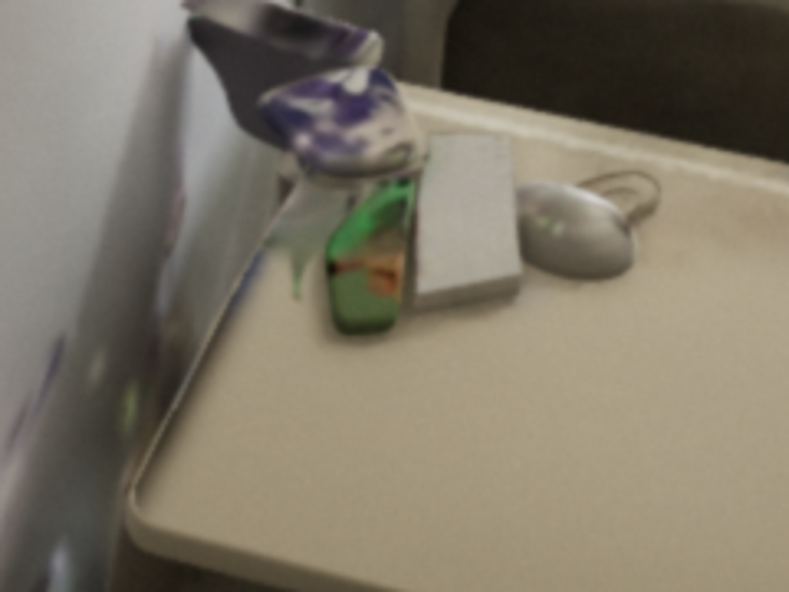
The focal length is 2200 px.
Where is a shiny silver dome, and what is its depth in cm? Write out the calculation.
Position in the image: (553, 215)
Edges: (516, 231), (633, 231)
Span in the image = 633 − 516 = 117 px
True span ≈ 11.5 cm
Distance = focal length × true span ÷ span in the image = 2200 × 11.5 ÷ 117 = 216.2 cm
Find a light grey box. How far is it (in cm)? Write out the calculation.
Position in the image: (461, 245)
Edges: (417, 223), (515, 223)
Span in the image = 515 − 417 = 98 px
True span ≈ 9.6 cm
Distance = focal length × true span ÷ span in the image = 2200 × 9.6 ÷ 98 = 215.5 cm
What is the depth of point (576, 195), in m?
2.169
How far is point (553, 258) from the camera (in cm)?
213.6
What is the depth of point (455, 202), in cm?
217.9
